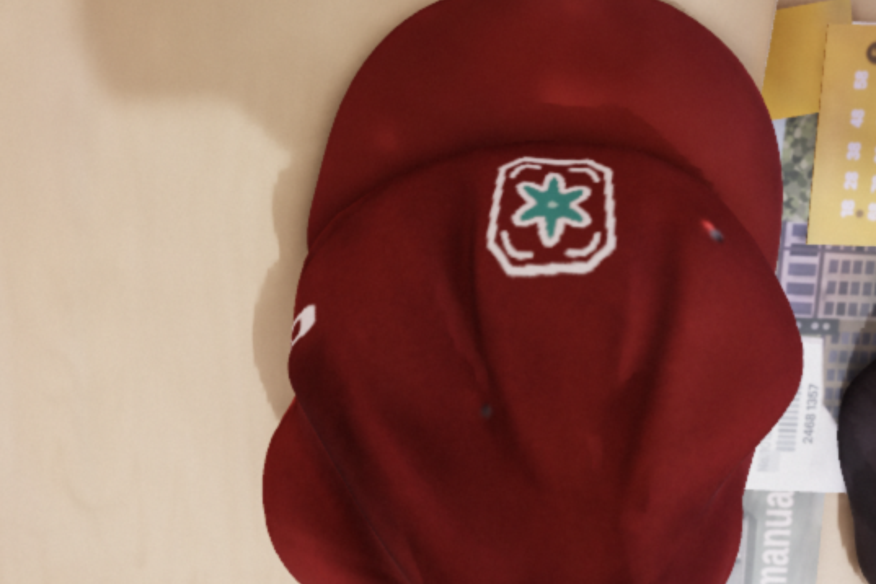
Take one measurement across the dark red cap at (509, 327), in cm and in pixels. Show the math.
Physical size ~ 16.4 cm
Opposite edges: (297, 289), (800, 380)
Apparent size = sqrt((800 - 297)**2 + (380 - 289)**2) = 511 px
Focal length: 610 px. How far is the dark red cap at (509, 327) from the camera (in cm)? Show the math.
Distance = focal length * physical size / apparent size = 610 * 16.4 / 511 = 19.6 cm
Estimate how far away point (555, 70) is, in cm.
23.3
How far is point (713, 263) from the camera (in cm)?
17.7
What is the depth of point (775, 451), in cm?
30.8
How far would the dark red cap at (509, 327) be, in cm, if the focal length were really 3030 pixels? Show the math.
Distance = focal length * physical size / apparent size = 3030 * 16.4 / 511 = 97.2 cm
